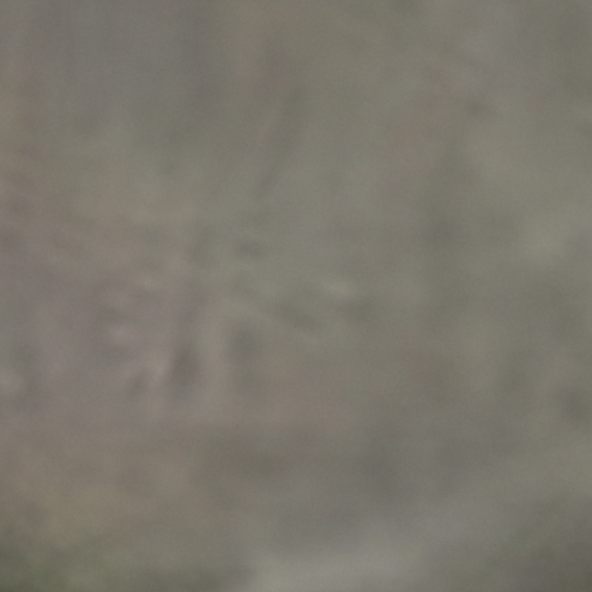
depth at the point at [131, 423] - 0.532 metres.
lens-to-point at [54, 202] distance - 0.547 metres.
camera-to-point at [193, 398] distance - 0.532 metres.
the point at [368, 546] distance from lens - 0.524 metres.
the point at [436, 76] camera distance - 0.550 metres.
the point at [589, 472] range from camera - 0.527 metres.
depth to the point at [376, 443] - 0.528 metres.
